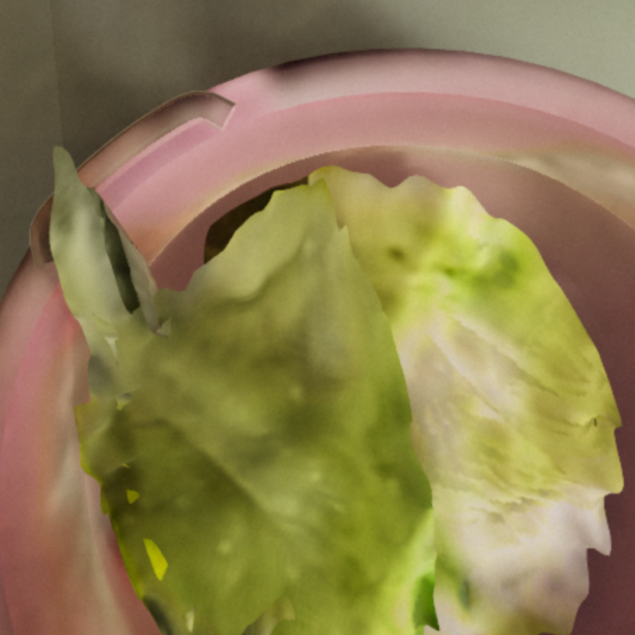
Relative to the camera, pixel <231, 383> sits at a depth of 6.7 in.
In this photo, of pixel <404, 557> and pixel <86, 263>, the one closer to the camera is pixel <86, 263>.
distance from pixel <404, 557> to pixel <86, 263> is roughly 3.6 in
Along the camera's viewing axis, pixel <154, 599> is 7.9 in out.
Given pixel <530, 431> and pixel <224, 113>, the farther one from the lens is pixel <530, 431>.
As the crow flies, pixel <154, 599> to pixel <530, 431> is 3.4 in.
